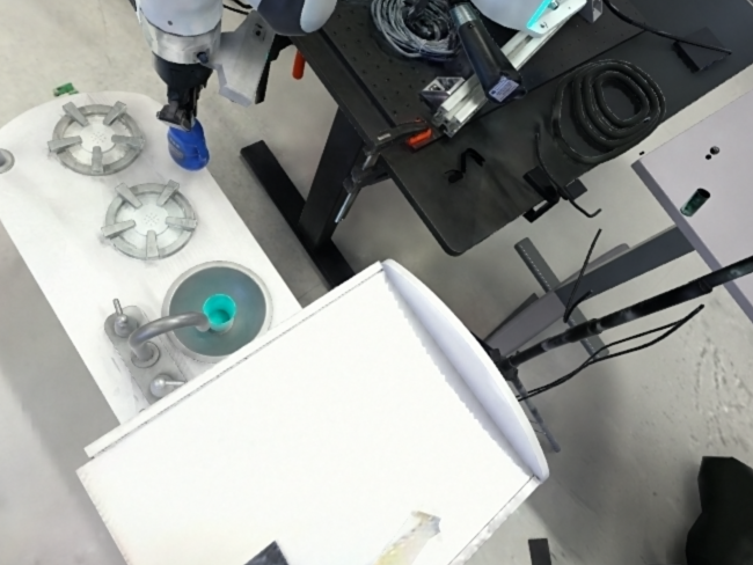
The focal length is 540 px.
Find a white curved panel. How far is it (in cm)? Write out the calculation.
Position in the image: (470, 357)
Edges: (399, 264), (547, 465)
Size in the image = sqrt((547 - 399)^2 + (465 - 264)^2) = 250 px
Physical size ≈ 22.6 cm
Distance = focal length * physical size / size in the image = 540 * 22.6 / 250 = 48.8 cm
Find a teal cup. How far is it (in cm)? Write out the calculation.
Position in the image: (224, 308)
Edges: (213, 295), (227, 326)
Size in the image = sqrt((227 - 213)^2 + (326 - 295)^2) = 34 px
Physical size ≈ 5.5 cm
Distance = focal length * physical size / size in the image = 540 * 5.5 / 34 = 87.4 cm
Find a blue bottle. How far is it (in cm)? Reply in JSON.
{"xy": [192, 153], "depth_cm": 85.0}
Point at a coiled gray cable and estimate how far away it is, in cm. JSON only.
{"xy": [438, 5], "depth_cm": 87.2}
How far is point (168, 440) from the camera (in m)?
0.43
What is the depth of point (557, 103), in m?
0.87
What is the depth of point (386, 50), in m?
0.81
